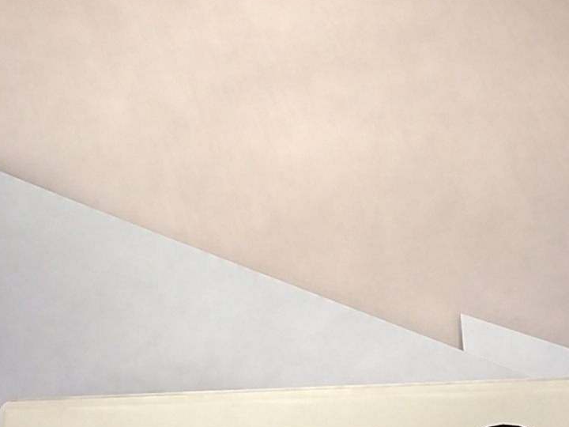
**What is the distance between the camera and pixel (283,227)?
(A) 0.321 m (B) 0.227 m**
(B) 0.227 m

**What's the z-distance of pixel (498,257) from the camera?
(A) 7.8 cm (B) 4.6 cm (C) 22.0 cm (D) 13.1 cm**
(C) 22.0 cm

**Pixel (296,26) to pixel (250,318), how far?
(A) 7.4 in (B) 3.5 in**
(B) 3.5 in

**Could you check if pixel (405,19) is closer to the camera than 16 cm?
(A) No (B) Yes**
(A) No

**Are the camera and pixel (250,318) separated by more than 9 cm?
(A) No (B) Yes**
(B) Yes

